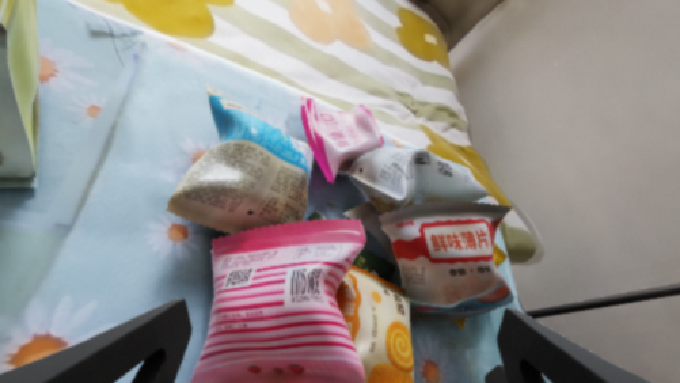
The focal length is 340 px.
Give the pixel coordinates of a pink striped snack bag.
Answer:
(274, 269)

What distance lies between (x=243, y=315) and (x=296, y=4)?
2.753 ft

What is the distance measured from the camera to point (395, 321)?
0.256m

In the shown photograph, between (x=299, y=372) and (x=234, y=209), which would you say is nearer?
(x=299, y=372)

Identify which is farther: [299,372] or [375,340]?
[375,340]

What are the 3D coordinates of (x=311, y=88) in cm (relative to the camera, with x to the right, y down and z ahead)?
(-6.0, -22.2, 75.9)

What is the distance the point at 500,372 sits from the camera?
19.1cm

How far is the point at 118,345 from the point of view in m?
0.077

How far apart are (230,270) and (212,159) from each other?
8.1 centimetres

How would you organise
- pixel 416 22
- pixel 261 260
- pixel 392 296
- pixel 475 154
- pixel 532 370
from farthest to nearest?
1. pixel 416 22
2. pixel 475 154
3. pixel 392 296
4. pixel 261 260
5. pixel 532 370

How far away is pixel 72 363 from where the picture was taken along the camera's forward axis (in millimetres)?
66

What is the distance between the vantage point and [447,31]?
1344 mm

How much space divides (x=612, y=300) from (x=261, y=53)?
0.785 m

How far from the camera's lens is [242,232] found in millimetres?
254

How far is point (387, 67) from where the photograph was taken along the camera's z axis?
944mm

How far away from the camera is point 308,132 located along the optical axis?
1.163 feet

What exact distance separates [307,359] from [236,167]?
5.48 inches

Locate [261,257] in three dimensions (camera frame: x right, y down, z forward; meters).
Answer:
(-0.054, 0.046, 0.235)
